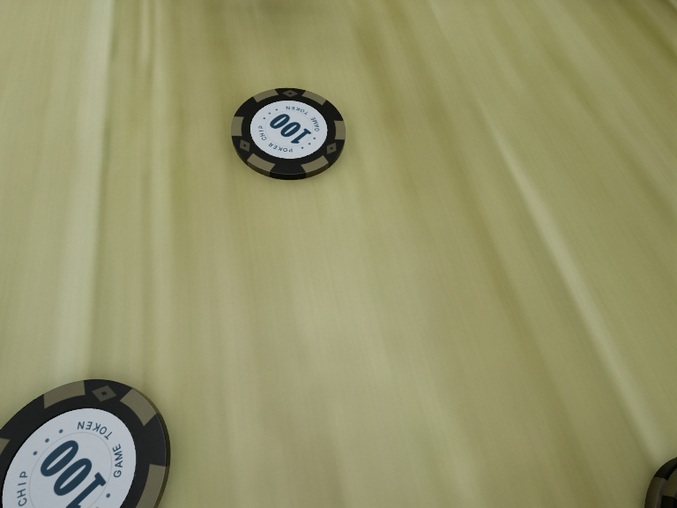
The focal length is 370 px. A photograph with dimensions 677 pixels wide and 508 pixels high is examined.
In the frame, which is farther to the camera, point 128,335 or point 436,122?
point 436,122

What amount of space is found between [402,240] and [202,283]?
6.2 centimetres

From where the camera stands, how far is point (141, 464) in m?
0.084

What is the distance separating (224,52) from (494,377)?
0.153 metres

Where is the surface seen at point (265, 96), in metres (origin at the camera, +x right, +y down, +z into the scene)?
(-0.027, -0.058, 0.136)

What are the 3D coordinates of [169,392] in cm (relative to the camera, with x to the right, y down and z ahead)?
(-4.3, 3.5, 9.4)

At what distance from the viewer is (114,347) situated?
0.097 meters

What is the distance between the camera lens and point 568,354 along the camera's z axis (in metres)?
0.107

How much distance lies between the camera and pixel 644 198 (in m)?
0.135

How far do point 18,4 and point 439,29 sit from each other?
0.579 ft

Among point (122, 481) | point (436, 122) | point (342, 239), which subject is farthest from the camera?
point (436, 122)

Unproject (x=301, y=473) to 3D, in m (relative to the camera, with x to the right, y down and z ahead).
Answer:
(-0.009, 0.052, 0.089)

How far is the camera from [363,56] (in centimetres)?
15.5

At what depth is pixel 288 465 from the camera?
8.9 centimetres

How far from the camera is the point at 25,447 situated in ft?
0.273

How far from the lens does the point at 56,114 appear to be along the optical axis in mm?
128

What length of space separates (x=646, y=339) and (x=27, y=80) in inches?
8.82

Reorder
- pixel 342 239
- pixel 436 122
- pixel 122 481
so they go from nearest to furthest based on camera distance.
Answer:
1. pixel 122 481
2. pixel 342 239
3. pixel 436 122

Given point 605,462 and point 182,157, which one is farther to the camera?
point 182,157

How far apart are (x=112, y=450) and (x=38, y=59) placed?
143mm

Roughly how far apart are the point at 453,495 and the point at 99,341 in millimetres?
98

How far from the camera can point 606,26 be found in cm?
18.0

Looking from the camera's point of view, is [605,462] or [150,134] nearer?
[605,462]
